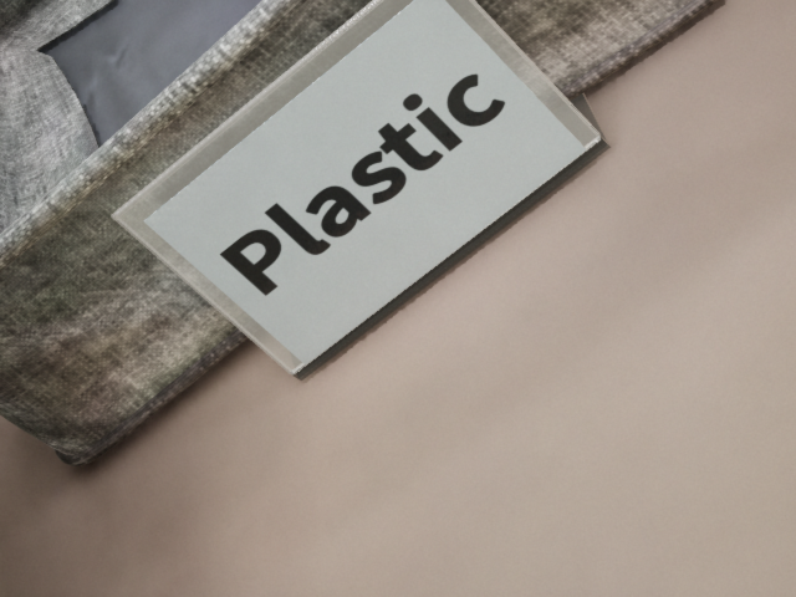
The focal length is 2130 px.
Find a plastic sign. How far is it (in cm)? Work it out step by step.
Position in the image: (331, 259)
Edges: (210, 303), (521, 49)
Span in the image = sqrt((521 - 210)^2 + (303 - 49)^2) = 402 px
Actual span ≈ 12.4 cm
Depth = focal length * actual span / span in the image = 2130 * 12.4 / 402 = 65.7 cm
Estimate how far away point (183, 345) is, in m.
0.69
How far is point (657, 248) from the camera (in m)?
0.61
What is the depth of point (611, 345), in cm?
60.6
